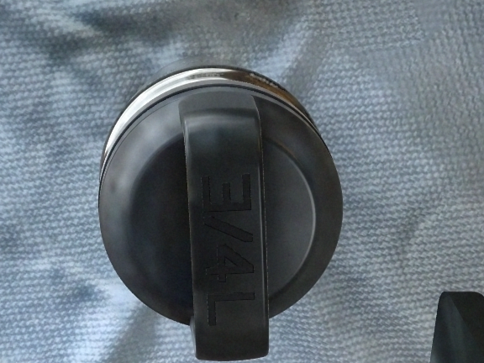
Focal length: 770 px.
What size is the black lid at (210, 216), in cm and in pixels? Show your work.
True span ≈ 7.5 cm
Edges: (148, 307), (289, 102)
Apparent span = √((289 - 148)² + (307 - 102)²) = 249 px
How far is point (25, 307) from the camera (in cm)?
49.1
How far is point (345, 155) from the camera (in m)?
0.477
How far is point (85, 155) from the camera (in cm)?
47.6
